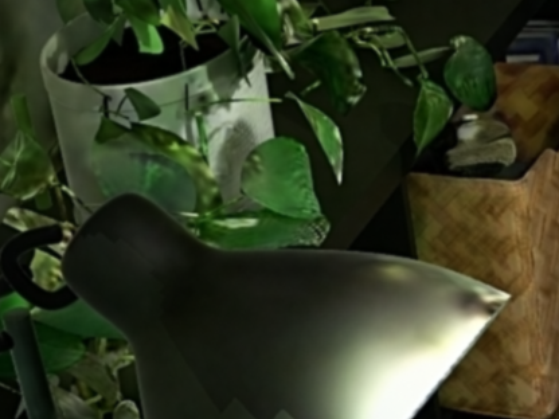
1. Along the viewing direction, how far away is the green plant located at (118, 101)?
Somewhere near 184 centimeters.
2. Tell me the distance from the camera to pixel (430, 207).
Pixel (430, 207) sits about 213 centimeters away.
3. Between pixel (391, 398) and pixel (8, 118), which is nearer the lens?
Pixel (391, 398).
4. Tell me which of pixel (367, 104) and pixel (453, 364) is more distant from the lens.
Pixel (367, 104).
5. distance camera pixel (278, 175)
Approximately 177 centimeters.
6. Distance of pixel (391, 129) from the lens?
About 213 centimeters.
7. Quick check: how far is the green plant located at (118, 101) from pixel (453, 364)?
~50 centimeters
